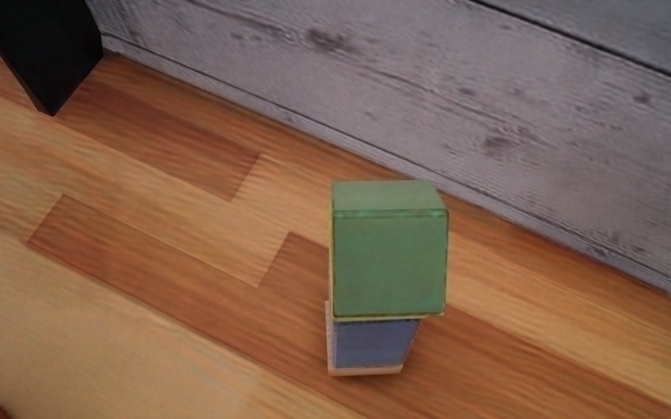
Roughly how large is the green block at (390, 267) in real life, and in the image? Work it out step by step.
Actual size ≈ 3.8 cm
Endpoints: (389, 180), (391, 316)
Size in the image = √((391 − 389)² + (316 − 180)²) = 136 px
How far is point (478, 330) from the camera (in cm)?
27.0
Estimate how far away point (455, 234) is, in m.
0.29
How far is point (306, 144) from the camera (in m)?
0.31
